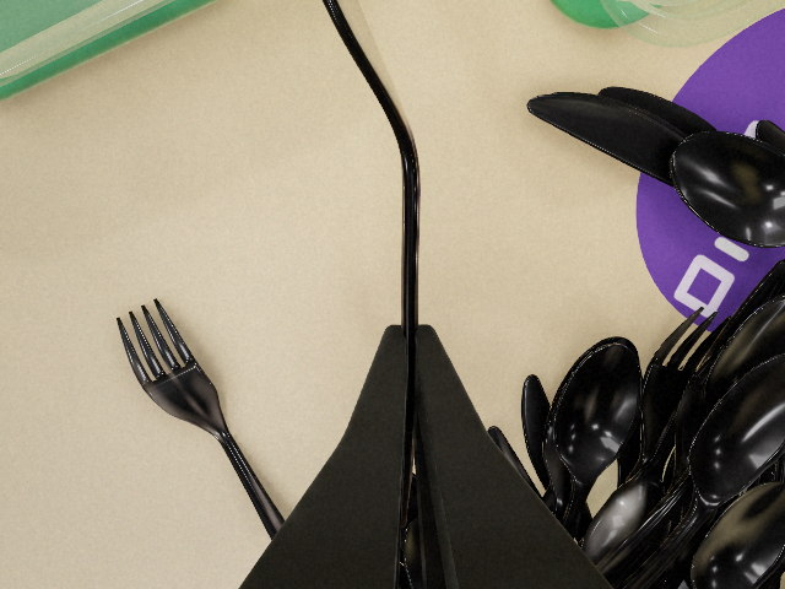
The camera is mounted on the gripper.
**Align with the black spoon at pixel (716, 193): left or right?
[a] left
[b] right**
b

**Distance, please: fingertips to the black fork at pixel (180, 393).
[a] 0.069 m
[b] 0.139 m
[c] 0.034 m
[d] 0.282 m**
b

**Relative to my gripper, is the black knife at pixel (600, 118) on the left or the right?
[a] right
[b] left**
a

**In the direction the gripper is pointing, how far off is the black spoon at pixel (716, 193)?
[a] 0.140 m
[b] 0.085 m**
b

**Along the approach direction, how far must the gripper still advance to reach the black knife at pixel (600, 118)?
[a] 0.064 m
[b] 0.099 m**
b

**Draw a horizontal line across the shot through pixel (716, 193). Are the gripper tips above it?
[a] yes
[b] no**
b

